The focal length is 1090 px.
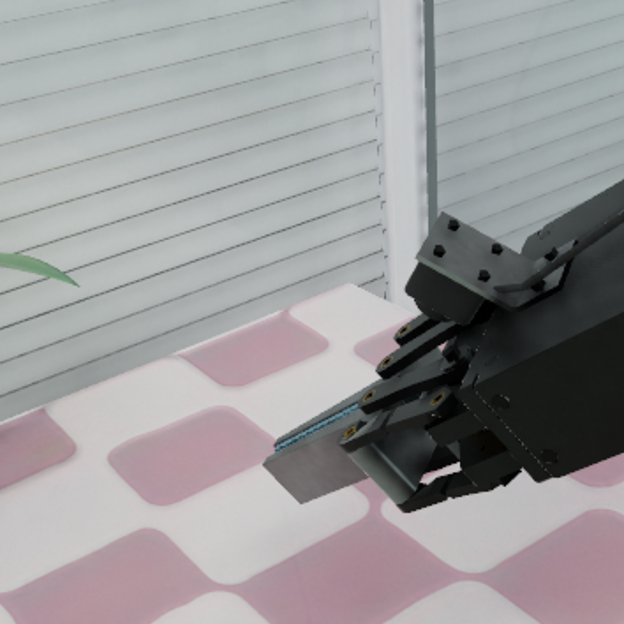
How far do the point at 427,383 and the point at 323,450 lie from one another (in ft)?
0.223

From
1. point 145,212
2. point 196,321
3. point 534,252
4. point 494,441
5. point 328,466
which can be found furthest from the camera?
point 196,321

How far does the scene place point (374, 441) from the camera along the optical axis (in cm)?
35.7

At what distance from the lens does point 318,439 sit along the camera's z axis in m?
0.406

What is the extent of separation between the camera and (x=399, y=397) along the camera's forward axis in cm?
36.9

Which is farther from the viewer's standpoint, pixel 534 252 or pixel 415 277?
pixel 534 252

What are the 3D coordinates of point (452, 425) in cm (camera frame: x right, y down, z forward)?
(4.3, 3.5, 33.0)

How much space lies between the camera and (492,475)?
0.335 meters

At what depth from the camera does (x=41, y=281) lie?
0.718 metres

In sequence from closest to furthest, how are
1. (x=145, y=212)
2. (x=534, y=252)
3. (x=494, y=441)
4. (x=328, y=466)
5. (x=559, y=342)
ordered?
(x=559, y=342), (x=494, y=441), (x=534, y=252), (x=328, y=466), (x=145, y=212)

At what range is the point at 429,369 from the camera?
361 mm

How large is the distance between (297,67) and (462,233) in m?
0.466

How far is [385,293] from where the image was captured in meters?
0.956

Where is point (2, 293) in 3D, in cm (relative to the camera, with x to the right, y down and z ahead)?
(-20.0, -1.2, 70.5)

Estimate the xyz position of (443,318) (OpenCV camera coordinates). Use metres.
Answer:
(0.043, 0.002, 0.355)

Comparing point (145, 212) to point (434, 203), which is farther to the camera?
point (434, 203)

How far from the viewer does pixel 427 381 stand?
355 mm

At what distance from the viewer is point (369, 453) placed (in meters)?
0.365

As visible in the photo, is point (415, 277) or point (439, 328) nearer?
point (415, 277)

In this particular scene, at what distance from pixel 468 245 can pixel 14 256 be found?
0.287 metres

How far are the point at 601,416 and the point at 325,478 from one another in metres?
0.142

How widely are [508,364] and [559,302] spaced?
0.026m
